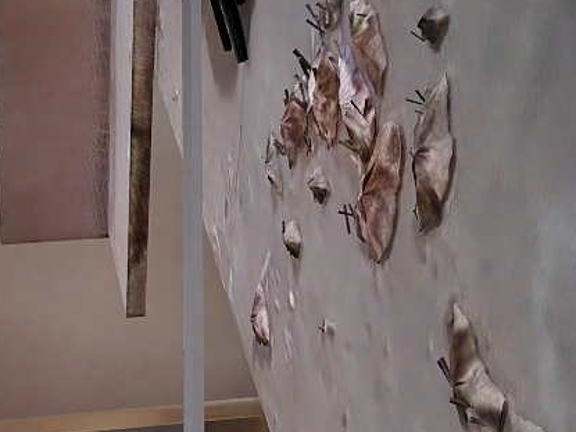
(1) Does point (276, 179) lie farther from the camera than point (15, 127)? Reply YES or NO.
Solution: NO
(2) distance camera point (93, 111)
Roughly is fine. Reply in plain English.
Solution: The photo places point (93, 111) at a depth of 76 centimetres.
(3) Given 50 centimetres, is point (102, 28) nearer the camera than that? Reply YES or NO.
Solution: NO
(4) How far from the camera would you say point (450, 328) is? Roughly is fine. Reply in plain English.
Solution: The distance between the lens and point (450, 328) is 27 centimetres.
